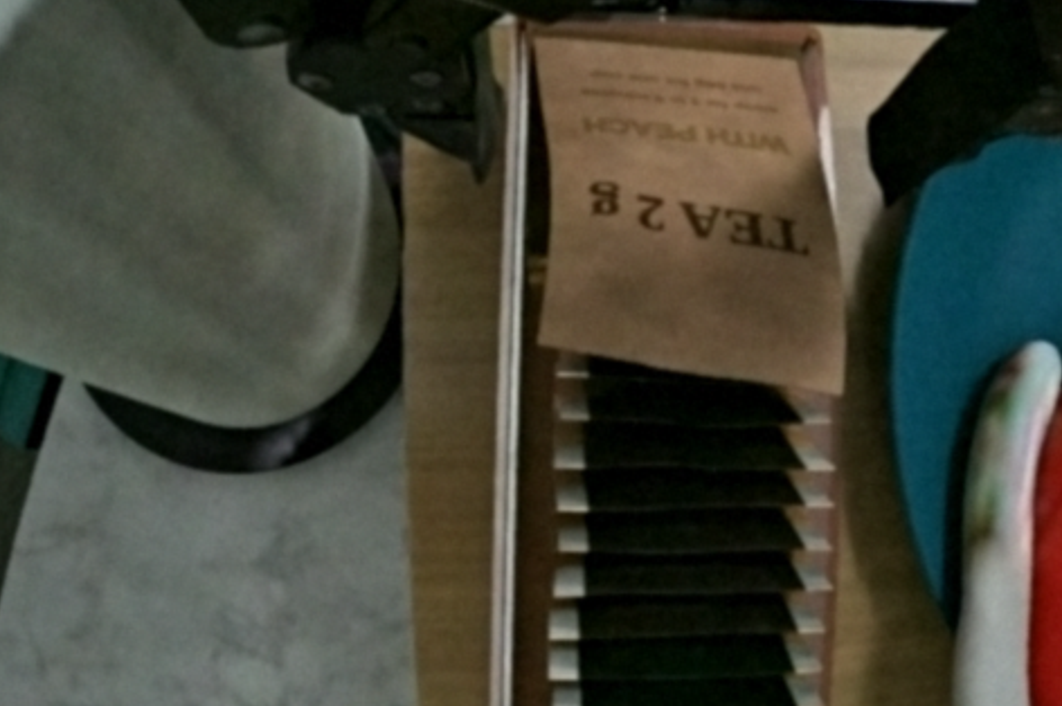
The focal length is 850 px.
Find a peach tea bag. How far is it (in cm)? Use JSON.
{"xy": [682, 264], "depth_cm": 17.8}
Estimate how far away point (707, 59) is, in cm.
19.9
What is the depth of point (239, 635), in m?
0.357
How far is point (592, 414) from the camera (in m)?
0.175
